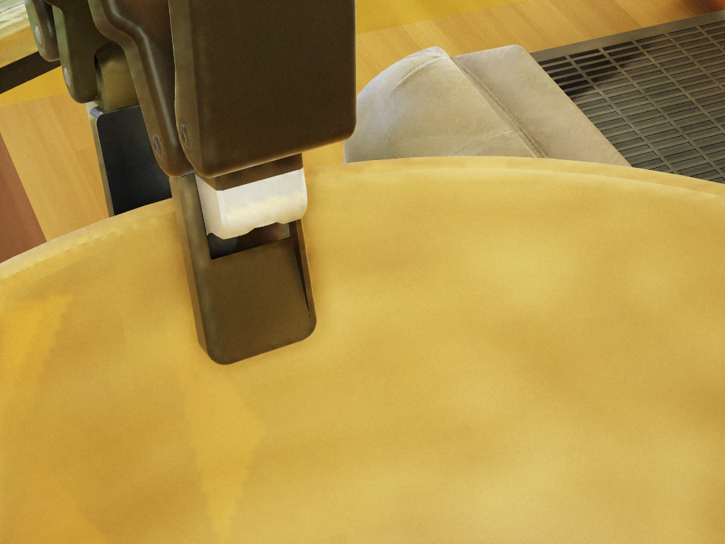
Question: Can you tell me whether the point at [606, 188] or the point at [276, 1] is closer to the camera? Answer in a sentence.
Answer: The point at [276, 1] is closest.

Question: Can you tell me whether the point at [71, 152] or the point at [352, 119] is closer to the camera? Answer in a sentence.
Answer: The point at [352, 119] is closest.

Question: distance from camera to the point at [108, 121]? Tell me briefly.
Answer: Around 30.2 cm.

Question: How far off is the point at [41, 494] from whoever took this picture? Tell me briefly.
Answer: Approximately 28.4 cm.

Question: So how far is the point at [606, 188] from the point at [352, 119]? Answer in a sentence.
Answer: I get 7.1 cm.

